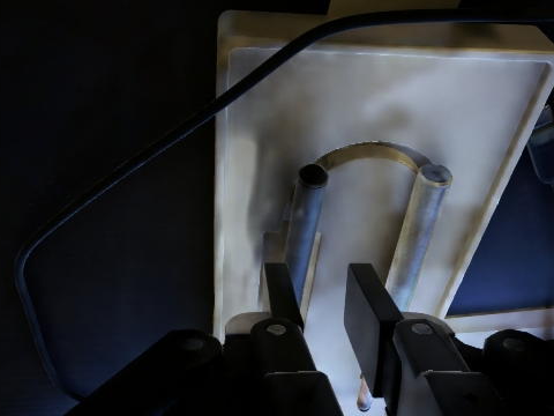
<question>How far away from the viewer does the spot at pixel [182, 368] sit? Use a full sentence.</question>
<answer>The depth at the spot at pixel [182, 368] is 4.4 inches.</answer>
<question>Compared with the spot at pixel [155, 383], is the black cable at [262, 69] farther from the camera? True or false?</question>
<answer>true</answer>
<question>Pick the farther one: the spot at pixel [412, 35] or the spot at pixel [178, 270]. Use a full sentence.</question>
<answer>From the camera's viewpoint, the farther of the spot at pixel [412, 35] and the spot at pixel [178, 270] is the spot at pixel [178, 270].</answer>
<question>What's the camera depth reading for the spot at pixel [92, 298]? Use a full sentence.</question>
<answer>From where the picture was taken, the spot at pixel [92, 298] is about 9.4 inches away.</answer>
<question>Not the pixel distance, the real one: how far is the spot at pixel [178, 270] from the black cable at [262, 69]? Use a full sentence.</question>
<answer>A string stretched from the spot at pixel [178, 270] to the black cable at [262, 69] would measure 4.4 inches.</answer>
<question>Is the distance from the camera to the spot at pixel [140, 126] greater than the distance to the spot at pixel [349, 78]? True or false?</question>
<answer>true</answer>
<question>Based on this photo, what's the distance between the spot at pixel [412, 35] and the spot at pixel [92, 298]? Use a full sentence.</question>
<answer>The spot at pixel [92, 298] lies at a distance from the spot at pixel [412, 35] of about 6.6 inches.</answer>
